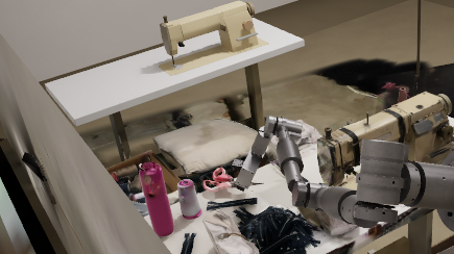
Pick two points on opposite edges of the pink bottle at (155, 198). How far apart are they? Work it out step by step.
Actual size ≈ 6.4 cm
Edges: (146, 201), (168, 196)
Size in the image = √((168 - 146)² + (201 - 196)²) = 23 px
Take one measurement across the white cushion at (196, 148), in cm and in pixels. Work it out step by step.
Actual size ≈ 42.6 cm
Edges: (166, 159), (253, 130)
Size in the image = √((253 - 166)² + (159 - 130)²) = 92 px
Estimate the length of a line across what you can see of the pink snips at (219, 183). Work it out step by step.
Actual size ≈ 8.1 cm
Edges: (211, 192), (229, 175)
Size in the image = √((229 - 211)² + (192 - 175)²) = 25 px
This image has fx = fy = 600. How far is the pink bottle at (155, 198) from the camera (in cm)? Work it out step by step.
Depth = focal length × actual size / size in the image = 600 × 6.4 / 23 = 167.0 cm
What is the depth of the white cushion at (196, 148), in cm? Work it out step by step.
Depth = focal length × actual size / size in the image = 600 × 42.6 / 92 = 277.8 cm
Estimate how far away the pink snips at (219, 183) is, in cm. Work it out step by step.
Depth = focal length × actual size / size in the image = 600 × 8.1 / 25 = 194.4 cm
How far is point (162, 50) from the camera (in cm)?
314.7
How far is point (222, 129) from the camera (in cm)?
270.0
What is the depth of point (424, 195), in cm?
104.1
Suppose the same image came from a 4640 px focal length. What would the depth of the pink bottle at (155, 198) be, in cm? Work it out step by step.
Depth = focal length × actual size / size in the image = 4640 × 6.4 / 23 = 1291.1 cm
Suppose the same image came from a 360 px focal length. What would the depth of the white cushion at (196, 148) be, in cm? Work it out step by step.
Depth = focal length × actual size / size in the image = 360 × 42.6 / 92 = 166.7 cm
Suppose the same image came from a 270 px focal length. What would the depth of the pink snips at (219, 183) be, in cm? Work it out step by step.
Depth = focal length × actual size / size in the image = 270 × 8.1 / 25 = 87.5 cm
